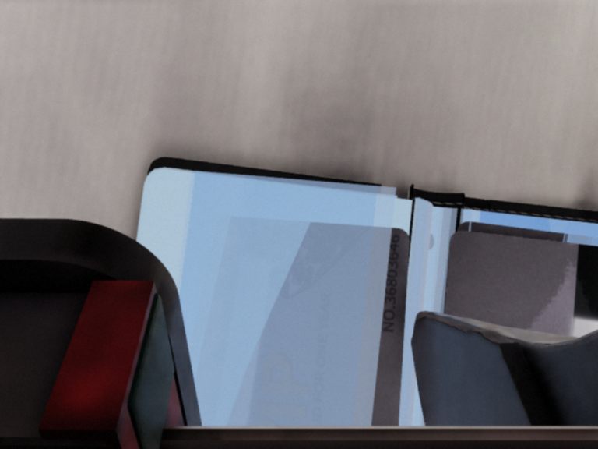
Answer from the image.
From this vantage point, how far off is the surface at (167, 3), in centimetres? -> 17.0
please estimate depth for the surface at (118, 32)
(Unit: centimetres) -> 16.8
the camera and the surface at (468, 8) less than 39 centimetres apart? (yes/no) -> Yes.
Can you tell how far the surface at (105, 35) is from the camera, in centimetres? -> 16.7
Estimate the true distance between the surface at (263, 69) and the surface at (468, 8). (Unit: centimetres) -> 6.3
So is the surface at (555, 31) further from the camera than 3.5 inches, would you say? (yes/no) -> Yes.
